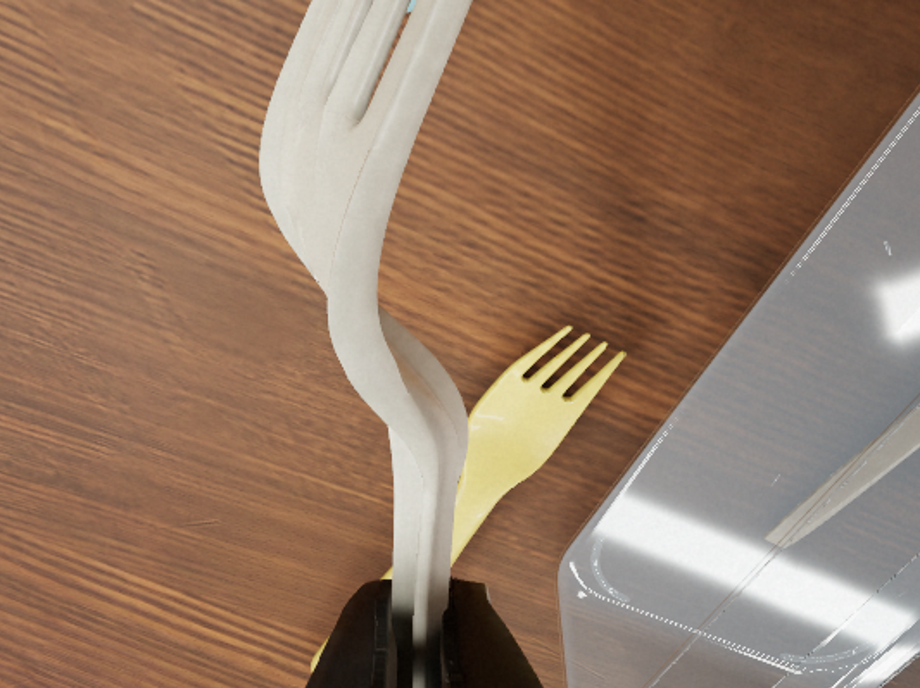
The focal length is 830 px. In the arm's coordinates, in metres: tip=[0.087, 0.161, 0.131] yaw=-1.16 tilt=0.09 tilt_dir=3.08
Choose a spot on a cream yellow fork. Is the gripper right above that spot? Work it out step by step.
Cream yellow fork: pixel (496, 442)
Spot straight below the gripper: (427, 227)
Gap right in the image ≈ 0.020 m
Gap up in the image ≈ -0.060 m
Image right, in the arm's axes = (cos(yaw), sin(yaw)) = (cos(-1.16), sin(-1.16)) = (0.399, -0.917)
Image up, in the arm's axes = (-sin(yaw), cos(yaw)) = (0.917, 0.399)
Move = gap right × image right + gap up × image up = 0.020 × (0.399, -0.917) + (-0.060) × (0.917, 0.399) = (-0.047, -0.042) m
New position = tip + move = (0.087, 0.161) + (-0.047, -0.042) = (0.040, 0.119) m
Distance to move = √((-0.047)² + (-0.042)²) = 0.063 m
Lined up (within 0.02 m)? 0.063 ≥ 0.02, so no
